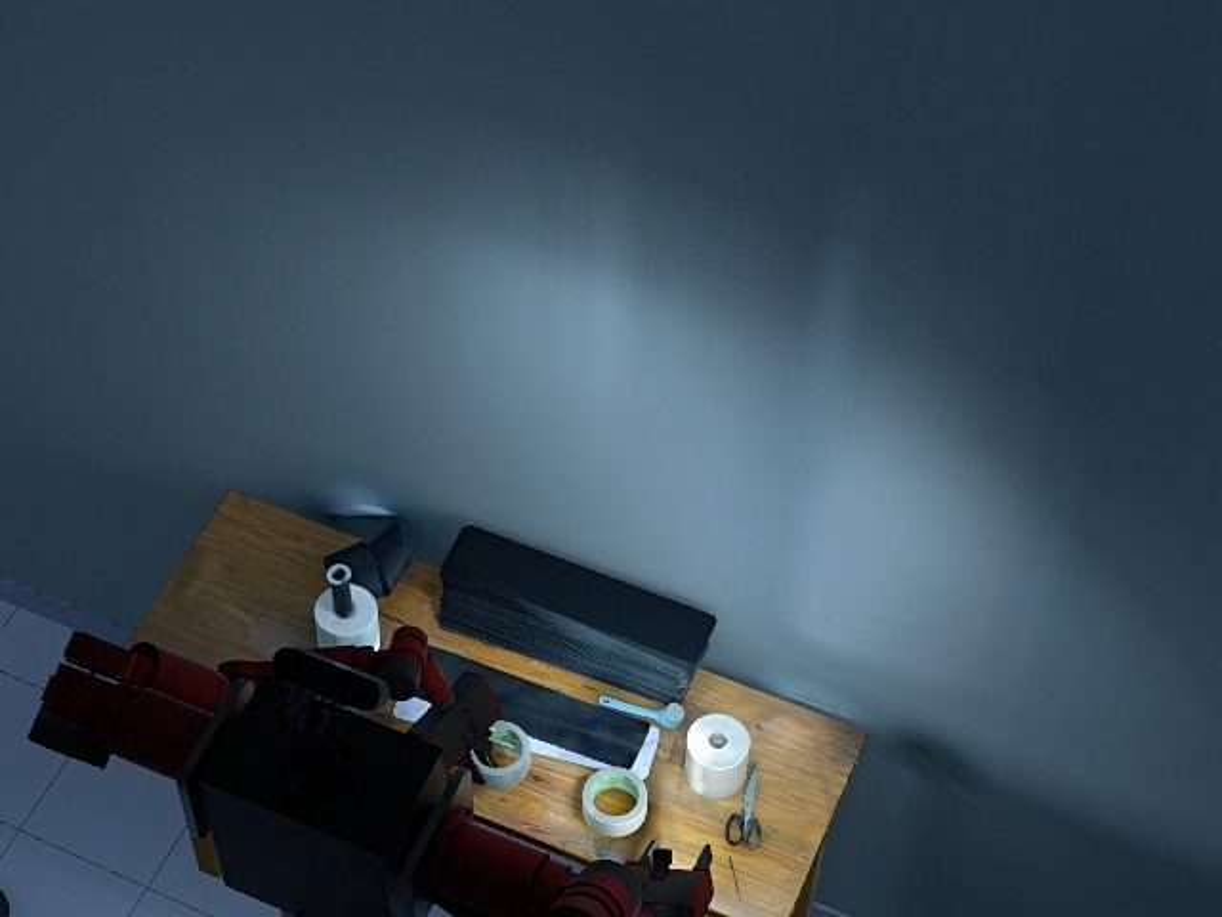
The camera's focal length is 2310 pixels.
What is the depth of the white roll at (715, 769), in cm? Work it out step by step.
True size ≈ 14.3 cm
Edge pixels: (713, 800), (720, 714)
Size in the image = √((720 - 713)² + (800 - 714)²) = 86 px
Depth = focal length · true size / size in the image = 2310 · 14.3 / 86 = 384.1 cm
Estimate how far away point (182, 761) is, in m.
3.25
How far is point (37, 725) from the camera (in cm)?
330.6
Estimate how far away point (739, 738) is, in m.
3.76
